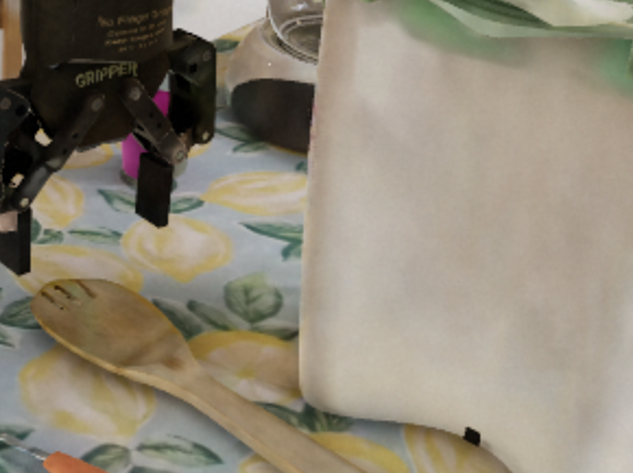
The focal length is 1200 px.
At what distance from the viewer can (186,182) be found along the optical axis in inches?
32.40

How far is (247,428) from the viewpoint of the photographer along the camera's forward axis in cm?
57.2

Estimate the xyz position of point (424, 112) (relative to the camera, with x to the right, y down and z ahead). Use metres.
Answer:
(0.044, -0.051, 0.504)

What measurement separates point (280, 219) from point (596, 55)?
0.37 metres

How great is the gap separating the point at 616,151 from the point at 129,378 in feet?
0.89

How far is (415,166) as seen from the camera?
0.52 meters

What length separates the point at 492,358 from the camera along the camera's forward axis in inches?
22.11

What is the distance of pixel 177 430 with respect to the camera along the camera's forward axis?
576mm

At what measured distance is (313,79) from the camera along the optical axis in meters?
0.89

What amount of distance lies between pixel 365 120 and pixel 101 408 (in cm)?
19.7

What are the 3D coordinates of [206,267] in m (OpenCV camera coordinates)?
(-0.066, 0.018, 0.720)

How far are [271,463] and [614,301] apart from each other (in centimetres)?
17.7

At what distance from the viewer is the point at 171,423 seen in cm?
58.0

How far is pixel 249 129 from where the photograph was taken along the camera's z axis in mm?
917
